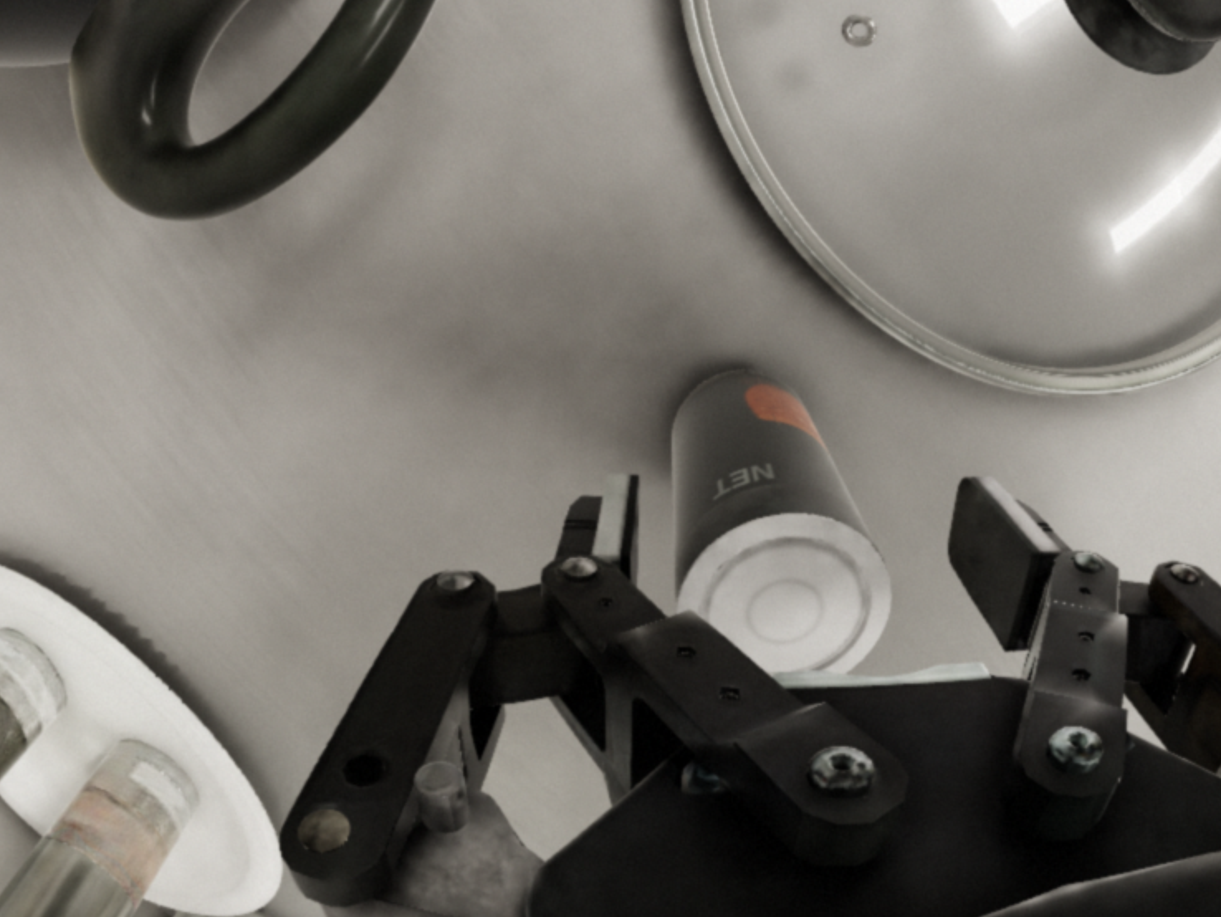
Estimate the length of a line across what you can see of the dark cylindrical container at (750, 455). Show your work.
Actual size ~ 3.7 cm
Edges: (671, 475), (820, 438)
Size in the image = sqrt((820 - 671)**2 + (475 - 438)**2) = 154 px
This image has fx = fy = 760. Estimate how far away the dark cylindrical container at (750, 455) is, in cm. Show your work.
Distance = focal length * actual size / size in the image = 760 * 3.7 / 154 = 18.3 cm
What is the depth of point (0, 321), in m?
0.216
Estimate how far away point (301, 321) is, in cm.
21.4
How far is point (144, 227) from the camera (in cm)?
20.6
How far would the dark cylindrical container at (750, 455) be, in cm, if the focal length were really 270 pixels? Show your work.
Distance = focal length * actual size / size in the image = 270 * 3.7 / 154 = 6.5 cm
